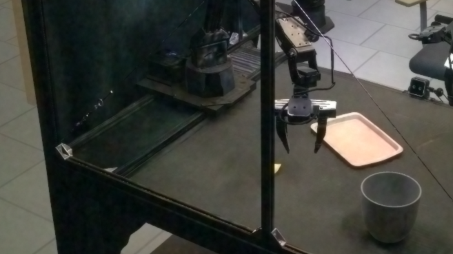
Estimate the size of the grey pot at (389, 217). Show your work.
Physical size ~ 14.7 cm
Edge pixels: (390, 172), (390, 242)
Size in pixels = 242 - 172 = 70 px
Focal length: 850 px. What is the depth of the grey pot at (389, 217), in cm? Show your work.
Depth = focal length * physical size / size in pixels = 850 * 14.7 / 70 = 178.5 cm
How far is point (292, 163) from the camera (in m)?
2.03
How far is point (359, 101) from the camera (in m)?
2.29
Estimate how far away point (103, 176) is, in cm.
195.1
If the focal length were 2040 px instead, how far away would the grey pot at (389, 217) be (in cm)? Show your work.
Depth = focal length * physical size / size in pixels = 2040 * 14.7 / 70 = 428.4 cm
